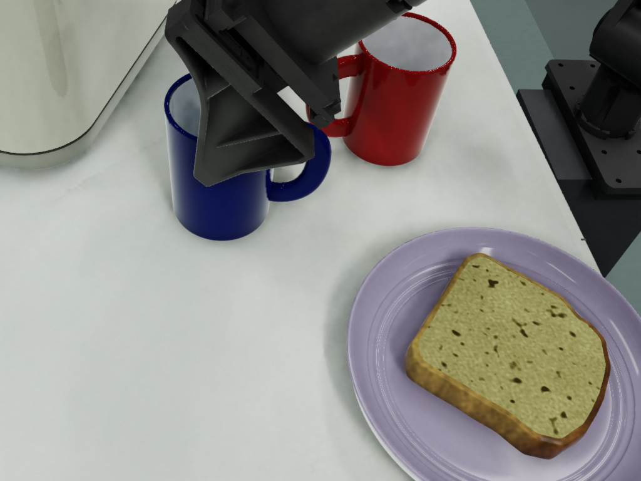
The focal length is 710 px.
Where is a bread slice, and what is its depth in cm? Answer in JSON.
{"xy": [521, 368], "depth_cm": 42.2}
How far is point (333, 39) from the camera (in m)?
0.34
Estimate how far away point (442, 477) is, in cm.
39.4
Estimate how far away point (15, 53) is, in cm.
41.9
